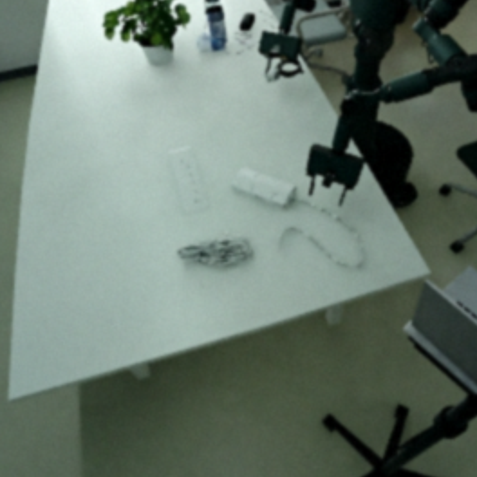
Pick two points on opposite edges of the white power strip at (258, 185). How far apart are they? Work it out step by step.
Real size: about 20.6 cm
Edges: (235, 177), (290, 197)
Size in the image = sqrt((290 - 235)^2 + (197 - 177)^2) = 59 px
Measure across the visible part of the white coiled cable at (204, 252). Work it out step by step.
Real size: about 20.8 cm
Edges: (180, 257), (249, 243)
Size in the image = sqrt((249 - 180)^2 + (257 - 243)^2) = 70 px
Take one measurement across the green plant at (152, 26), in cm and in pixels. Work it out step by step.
Real size: about 38.0 cm
Edges: (106, 39), (189, 16)
Size in the image = sqrt((189 - 106)^2 + (39 - 16)^2) = 86 px
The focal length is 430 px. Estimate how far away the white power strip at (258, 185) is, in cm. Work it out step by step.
Distance from the camera = focal length * real size / size in the image = 430 * 20.6 / 59 = 150.1 cm
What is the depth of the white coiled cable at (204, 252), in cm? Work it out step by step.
Distance from the camera = focal length * real size / size in the image = 430 * 20.8 / 70 = 127.8 cm
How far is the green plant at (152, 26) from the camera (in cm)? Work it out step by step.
Distance from the camera = focal length * real size / size in the image = 430 * 38.0 / 86 = 190.0 cm
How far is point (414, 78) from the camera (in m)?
1.05
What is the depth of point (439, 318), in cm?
79.8
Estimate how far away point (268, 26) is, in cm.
207.9
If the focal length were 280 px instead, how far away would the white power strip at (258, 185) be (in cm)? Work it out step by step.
Distance from the camera = focal length * real size / size in the image = 280 * 20.6 / 59 = 97.8 cm
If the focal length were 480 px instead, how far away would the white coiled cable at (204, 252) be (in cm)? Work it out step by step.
Distance from the camera = focal length * real size / size in the image = 480 * 20.8 / 70 = 142.6 cm
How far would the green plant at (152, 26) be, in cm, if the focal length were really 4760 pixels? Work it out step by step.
Distance from the camera = focal length * real size / size in the image = 4760 * 38.0 / 86 = 2103.3 cm
